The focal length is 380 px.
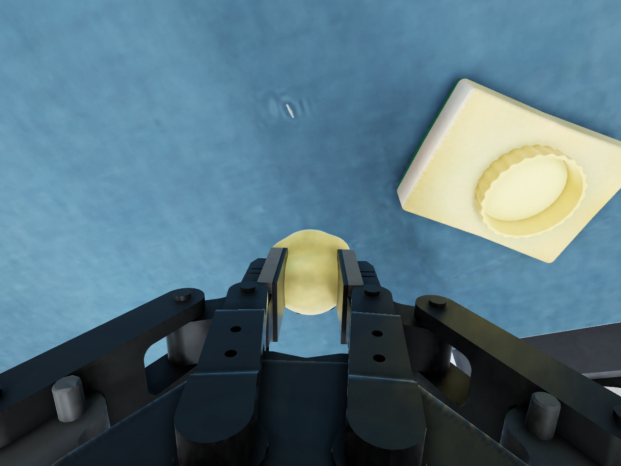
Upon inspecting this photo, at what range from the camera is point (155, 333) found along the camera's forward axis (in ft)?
0.313

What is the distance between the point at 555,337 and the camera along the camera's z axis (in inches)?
14.19

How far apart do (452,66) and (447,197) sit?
0.064 metres

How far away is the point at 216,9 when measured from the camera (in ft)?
0.568

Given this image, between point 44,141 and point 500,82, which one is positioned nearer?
point 500,82

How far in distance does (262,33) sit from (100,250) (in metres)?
0.181

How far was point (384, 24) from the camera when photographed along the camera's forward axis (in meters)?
0.175

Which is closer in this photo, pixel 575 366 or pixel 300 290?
pixel 300 290

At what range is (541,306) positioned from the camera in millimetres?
279

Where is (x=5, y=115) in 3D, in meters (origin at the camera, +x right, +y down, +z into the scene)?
(-0.166, -0.064, 0.206)

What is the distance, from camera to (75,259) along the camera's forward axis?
266mm

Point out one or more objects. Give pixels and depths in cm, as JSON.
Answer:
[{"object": "round yellow container", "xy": [510, 190], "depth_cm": 19.2}]

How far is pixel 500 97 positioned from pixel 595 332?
0.988 ft

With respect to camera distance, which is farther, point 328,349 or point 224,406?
point 328,349

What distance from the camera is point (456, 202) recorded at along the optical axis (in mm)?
199

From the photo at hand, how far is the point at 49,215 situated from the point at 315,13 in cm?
20.5

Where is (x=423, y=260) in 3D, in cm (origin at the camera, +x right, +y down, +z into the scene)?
(7.7, 1.9, 25.7)

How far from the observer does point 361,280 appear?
126 mm
